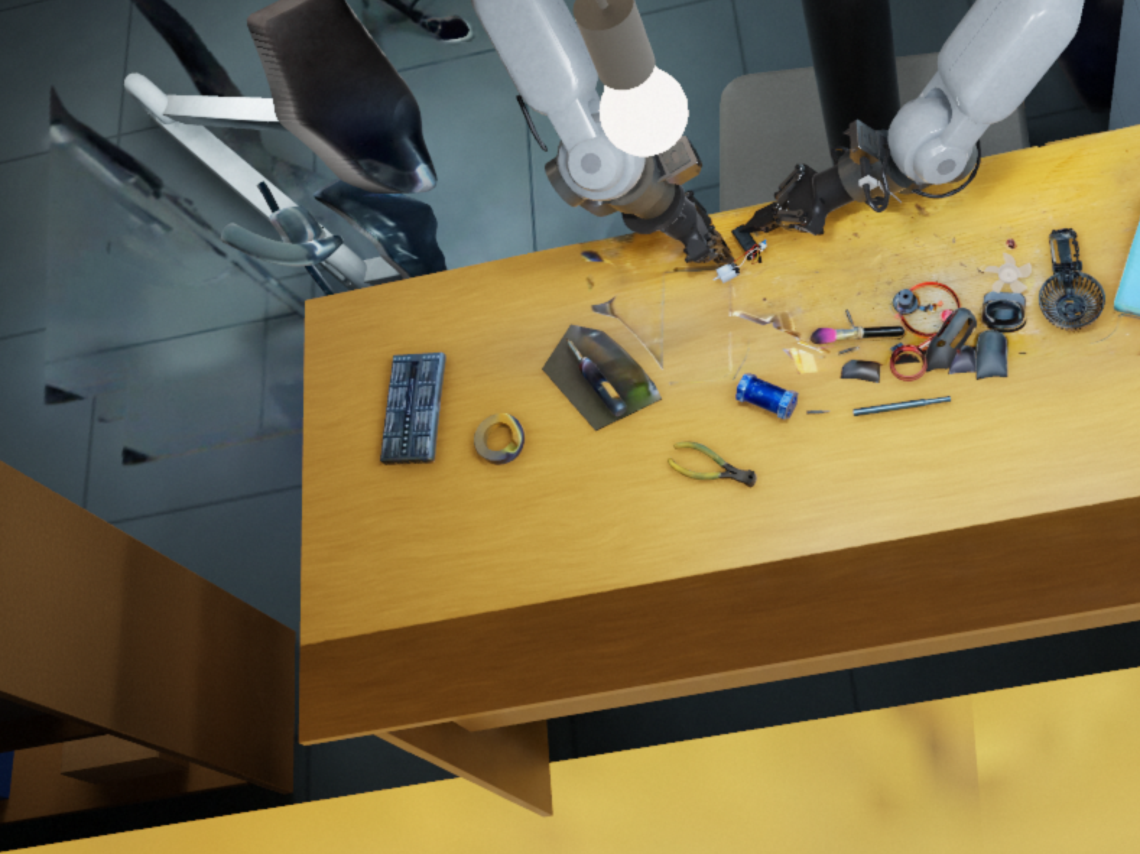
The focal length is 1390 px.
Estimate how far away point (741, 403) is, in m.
1.701
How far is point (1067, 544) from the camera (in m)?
1.543
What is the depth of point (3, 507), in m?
1.846
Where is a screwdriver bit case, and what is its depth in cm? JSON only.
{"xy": [402, 437], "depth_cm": 175.8}
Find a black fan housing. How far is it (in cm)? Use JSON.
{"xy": [1065, 276], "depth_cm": 167.0}
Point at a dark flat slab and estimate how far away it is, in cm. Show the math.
Pixel: (598, 346)
Edge pixels: (570, 401), (626, 352)
Apparent span = √((626 − 570)² + (401 − 352)²) = 74 px
Physical span ≈ 9.4 cm
Depth = focal length × physical span / apparent span = 1390 × 9.4 / 74 = 176.6 cm
